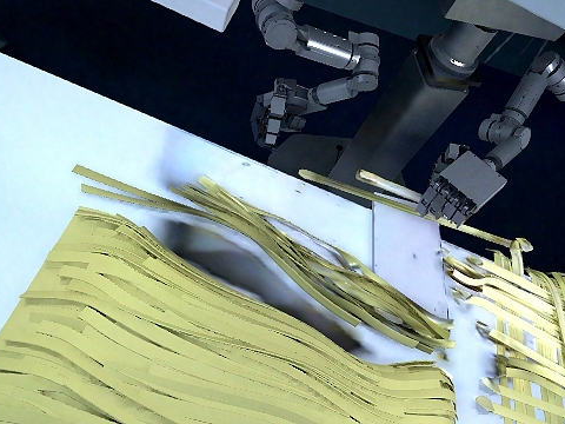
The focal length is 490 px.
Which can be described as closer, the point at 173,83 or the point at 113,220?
the point at 113,220

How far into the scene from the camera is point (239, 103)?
7.986ft

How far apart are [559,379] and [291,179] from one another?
84.5cm

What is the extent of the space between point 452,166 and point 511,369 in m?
0.511

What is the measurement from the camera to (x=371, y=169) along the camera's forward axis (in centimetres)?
152.5

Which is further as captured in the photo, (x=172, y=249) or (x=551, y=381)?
(x=551, y=381)

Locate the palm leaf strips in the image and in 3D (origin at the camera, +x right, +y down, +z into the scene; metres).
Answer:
[317, 295], at (0.080, 0.189, 1.118)

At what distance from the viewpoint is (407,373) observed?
3.224 feet

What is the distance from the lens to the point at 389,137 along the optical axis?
1.397 m

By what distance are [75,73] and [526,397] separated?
6.971 ft

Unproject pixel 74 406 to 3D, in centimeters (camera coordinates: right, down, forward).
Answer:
(-32.3, 30.4, 78.3)

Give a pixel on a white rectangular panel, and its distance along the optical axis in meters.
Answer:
(416, 262), 1.254 meters

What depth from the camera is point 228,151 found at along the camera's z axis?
49.98 inches

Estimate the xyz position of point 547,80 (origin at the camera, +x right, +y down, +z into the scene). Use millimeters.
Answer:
(733, -363, 1321)

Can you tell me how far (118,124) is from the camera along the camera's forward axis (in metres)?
1.209

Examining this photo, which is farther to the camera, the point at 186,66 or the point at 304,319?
the point at 186,66

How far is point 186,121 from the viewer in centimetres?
227.4

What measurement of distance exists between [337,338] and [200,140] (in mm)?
593

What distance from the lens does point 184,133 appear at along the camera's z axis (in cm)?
125.5
